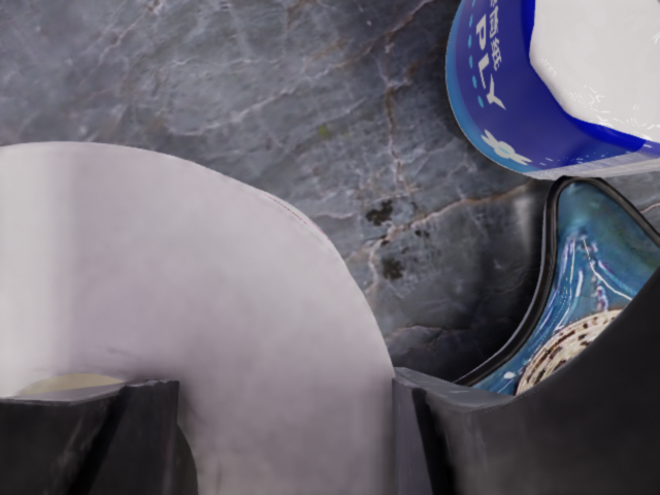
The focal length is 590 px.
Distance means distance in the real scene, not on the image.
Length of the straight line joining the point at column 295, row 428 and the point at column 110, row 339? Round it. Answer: 3 cm.
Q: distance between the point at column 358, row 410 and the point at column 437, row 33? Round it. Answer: 22 cm.
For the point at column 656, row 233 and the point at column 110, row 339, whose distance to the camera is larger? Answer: The point at column 656, row 233.
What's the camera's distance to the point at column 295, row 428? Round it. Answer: 9 cm.
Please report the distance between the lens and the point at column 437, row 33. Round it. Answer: 27 cm.
